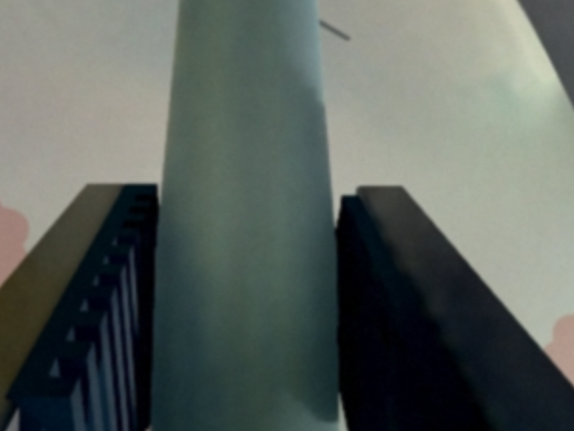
the spot at (96, 225) distance from lens - 0.06 metres
the spot at (173, 188) camera range - 0.07 metres
the spot at (322, 267) depth estimate - 0.07 metres
larger camera distance the spot at (251, 23) or the spot at (515, 345) - The spot at (251, 23)
the spot at (414, 223) distance from viewpoint - 0.06 metres
lens-to-spot at (108, 223) distance - 0.06 metres
